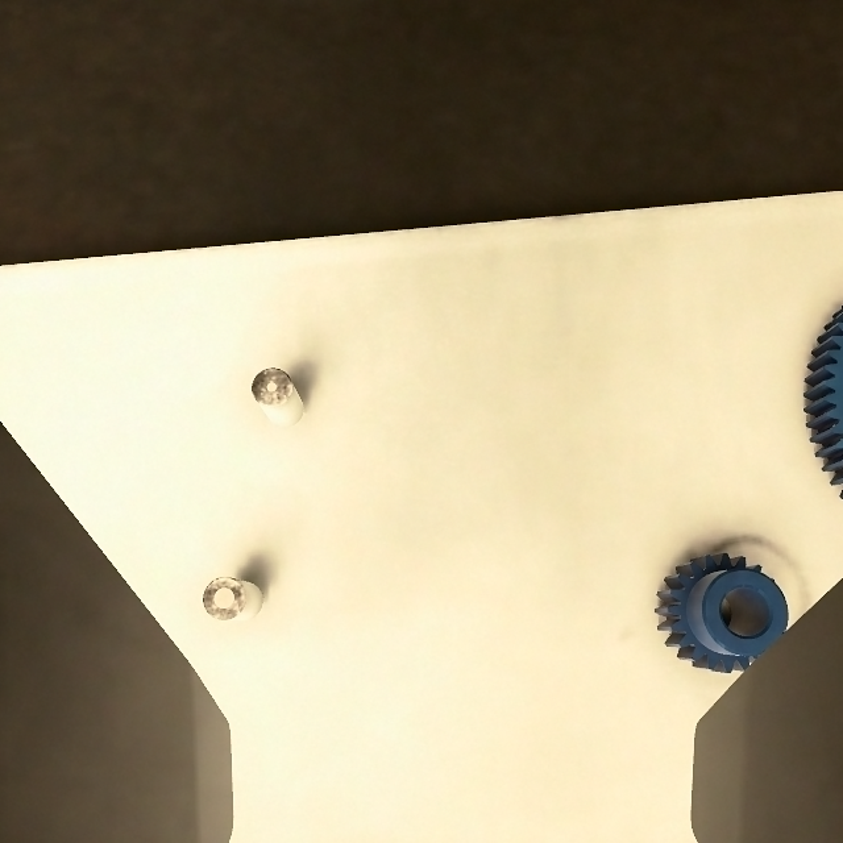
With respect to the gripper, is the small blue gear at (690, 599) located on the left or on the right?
Right
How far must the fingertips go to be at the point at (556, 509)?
0.098 meters
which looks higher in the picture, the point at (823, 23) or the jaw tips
The point at (823, 23)
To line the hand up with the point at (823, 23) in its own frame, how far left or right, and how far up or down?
Right: 0.091 meters, then up: 0.109 meters
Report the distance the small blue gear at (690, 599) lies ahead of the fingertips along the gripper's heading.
0.076 meters
